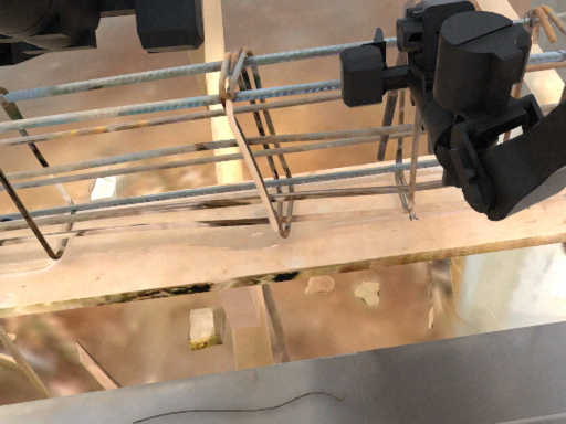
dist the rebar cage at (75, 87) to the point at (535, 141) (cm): 54.1
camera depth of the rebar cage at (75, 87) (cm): 68.8
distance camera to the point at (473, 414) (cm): 48.0
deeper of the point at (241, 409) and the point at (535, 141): point at (241, 409)
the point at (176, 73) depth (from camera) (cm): 68.3
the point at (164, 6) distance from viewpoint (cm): 35.9
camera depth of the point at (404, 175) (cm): 83.4
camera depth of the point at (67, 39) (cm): 35.2
